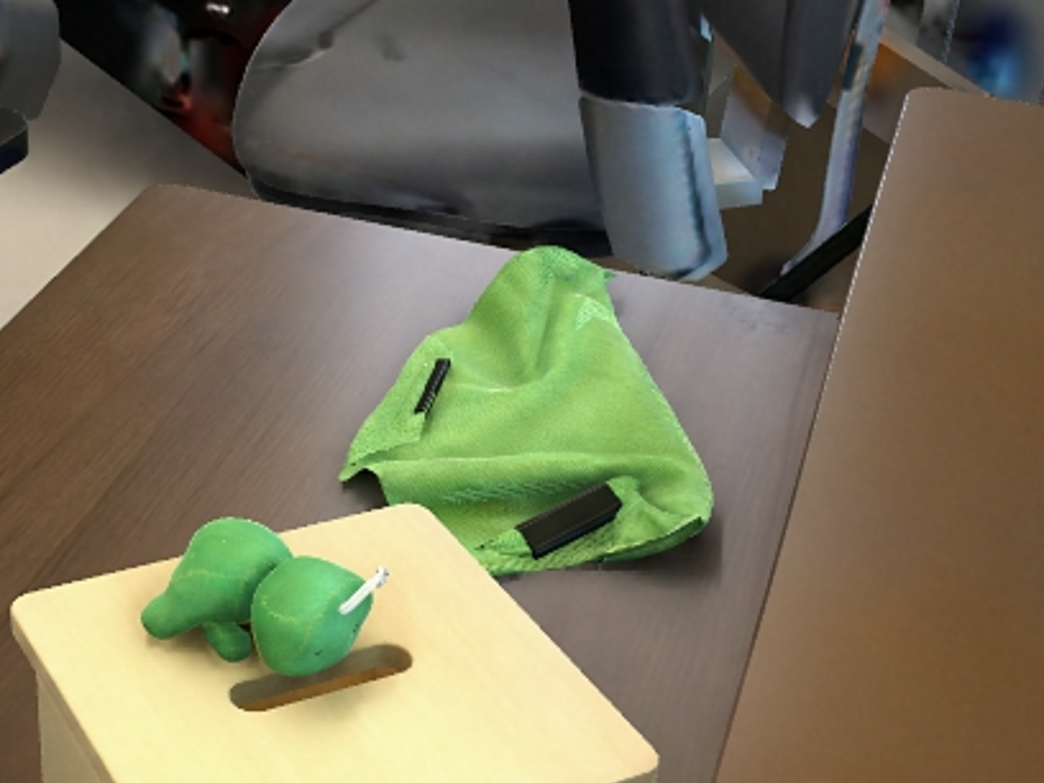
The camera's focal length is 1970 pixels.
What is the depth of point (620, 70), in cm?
144.2
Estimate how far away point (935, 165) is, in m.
0.88
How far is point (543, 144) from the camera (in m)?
1.64
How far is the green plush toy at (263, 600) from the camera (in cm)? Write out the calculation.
Physical size ≈ 5.9 cm
Edges: (174, 568), (357, 634)
Apparent size = √((357 - 174)² + (634 - 568)²) = 195 px
Depth = focal length · physical size / apparent size = 1970 · 5.9 / 195 = 59.6 cm
